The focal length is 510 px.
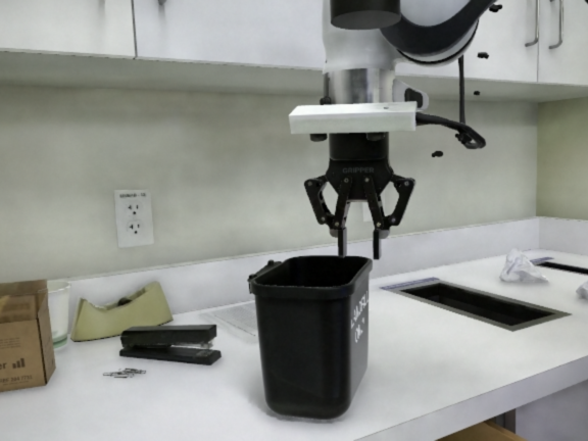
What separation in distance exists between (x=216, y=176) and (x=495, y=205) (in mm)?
892

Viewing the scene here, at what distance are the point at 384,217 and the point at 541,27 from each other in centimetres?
76.6

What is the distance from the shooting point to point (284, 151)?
119.4 cm

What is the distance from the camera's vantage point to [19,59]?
2.339ft

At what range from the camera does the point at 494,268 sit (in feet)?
4.45

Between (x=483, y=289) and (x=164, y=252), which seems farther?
(x=483, y=289)

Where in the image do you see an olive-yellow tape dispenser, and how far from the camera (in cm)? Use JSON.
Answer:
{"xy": [143, 306], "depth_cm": 97.9}

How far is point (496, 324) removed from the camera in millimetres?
917

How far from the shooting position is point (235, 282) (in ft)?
3.71

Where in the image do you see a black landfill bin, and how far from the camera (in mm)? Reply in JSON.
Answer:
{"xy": [297, 320], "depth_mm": 584}

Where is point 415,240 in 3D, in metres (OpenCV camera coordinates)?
(0.328, 0.054, 1.369)

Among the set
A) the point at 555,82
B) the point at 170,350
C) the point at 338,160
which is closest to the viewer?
the point at 338,160

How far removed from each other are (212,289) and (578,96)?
45.77 inches

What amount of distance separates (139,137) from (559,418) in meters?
0.90

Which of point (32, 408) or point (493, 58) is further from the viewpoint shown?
point (493, 58)

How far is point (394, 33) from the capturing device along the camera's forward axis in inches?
19.43

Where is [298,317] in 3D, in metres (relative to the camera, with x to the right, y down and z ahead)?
(0.005, 0.111, 0.583)

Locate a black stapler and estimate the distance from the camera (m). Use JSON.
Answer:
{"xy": [132, 344], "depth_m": 0.839}

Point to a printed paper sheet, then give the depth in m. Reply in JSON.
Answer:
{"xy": [243, 324], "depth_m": 0.979}

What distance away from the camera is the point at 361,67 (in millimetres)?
576

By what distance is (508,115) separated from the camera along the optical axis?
1541mm
